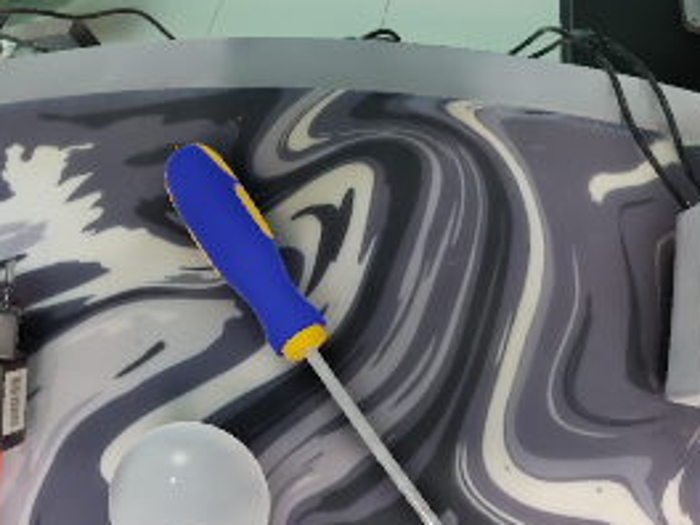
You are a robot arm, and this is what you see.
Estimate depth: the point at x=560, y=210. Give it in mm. Approximately 215 mm
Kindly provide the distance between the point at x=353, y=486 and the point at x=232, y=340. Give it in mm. Approximately 70 mm
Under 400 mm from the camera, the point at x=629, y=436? Yes
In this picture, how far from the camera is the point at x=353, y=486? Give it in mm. Approximately 196 mm
